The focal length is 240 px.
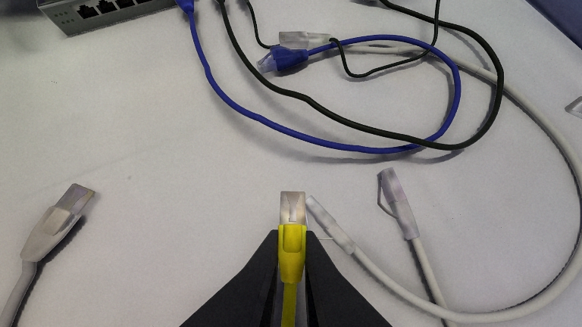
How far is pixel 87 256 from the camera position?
138 mm

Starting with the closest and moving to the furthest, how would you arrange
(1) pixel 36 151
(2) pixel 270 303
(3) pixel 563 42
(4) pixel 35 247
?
(2) pixel 270 303 → (4) pixel 35 247 → (1) pixel 36 151 → (3) pixel 563 42

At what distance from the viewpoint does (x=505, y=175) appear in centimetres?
16.2

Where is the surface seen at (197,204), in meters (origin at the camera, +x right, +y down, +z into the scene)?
(-0.060, 0.026, 0.149)

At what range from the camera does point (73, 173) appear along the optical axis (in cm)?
15.4

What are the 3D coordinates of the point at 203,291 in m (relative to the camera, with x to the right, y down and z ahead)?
(-0.050, 0.073, 0.133)

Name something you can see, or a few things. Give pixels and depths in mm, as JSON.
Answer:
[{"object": "gray network cable", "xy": [17, 295], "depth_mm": 125}, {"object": "yellow lead plug", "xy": [289, 250], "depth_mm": 100}, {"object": "black network cable", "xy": [495, 57], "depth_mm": 183}, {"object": "light gray cable plug", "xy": [48, 235], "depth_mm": 130}, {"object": "clear lead plug", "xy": [395, 202], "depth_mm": 142}, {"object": "blue network cable", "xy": [204, 61], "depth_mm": 165}]

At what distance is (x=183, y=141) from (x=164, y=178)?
2.8 centimetres

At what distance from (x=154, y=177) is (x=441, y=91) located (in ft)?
0.72

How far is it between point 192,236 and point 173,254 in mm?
14

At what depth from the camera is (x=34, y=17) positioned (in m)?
0.20

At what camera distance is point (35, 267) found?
0.13 meters

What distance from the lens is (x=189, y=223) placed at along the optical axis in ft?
0.48

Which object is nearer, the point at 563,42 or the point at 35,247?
the point at 35,247

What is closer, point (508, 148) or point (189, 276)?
point (189, 276)

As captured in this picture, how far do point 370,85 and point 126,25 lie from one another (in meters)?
0.21

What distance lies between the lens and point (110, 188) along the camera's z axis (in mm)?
151

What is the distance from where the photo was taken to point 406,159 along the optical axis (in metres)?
0.16
